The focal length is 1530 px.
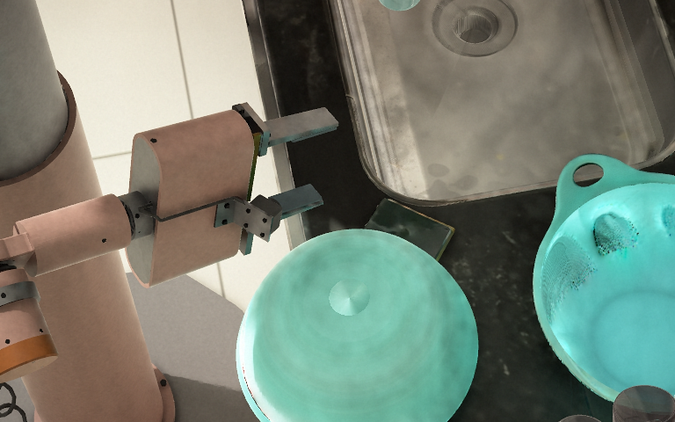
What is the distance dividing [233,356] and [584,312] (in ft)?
3.414

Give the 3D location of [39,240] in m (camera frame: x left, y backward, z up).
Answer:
(0.220, -1.134, -0.022)

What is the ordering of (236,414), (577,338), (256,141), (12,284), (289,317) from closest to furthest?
(12,284) < (256,141) < (289,317) < (577,338) < (236,414)

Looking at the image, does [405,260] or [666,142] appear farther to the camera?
[666,142]

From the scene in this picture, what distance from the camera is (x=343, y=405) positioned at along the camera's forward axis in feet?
4.200

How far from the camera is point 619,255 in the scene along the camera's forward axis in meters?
1.409

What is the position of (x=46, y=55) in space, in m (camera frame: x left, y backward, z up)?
(0.291, -1.528, 0.155)

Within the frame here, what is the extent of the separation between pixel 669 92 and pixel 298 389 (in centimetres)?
52.9

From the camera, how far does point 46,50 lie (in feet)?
5.012

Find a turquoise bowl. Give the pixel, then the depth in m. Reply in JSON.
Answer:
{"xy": [388, 337], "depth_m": 1.275}

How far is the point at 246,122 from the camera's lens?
1.185m

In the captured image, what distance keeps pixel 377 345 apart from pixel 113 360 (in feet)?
2.637

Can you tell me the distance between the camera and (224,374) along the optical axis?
2339 mm

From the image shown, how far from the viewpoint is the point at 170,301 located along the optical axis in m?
2.406

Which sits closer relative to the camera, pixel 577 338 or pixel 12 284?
pixel 12 284

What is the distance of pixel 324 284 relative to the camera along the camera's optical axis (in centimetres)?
129.9

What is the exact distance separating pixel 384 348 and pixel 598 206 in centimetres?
24.7

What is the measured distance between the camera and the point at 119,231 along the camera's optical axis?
1.165 m
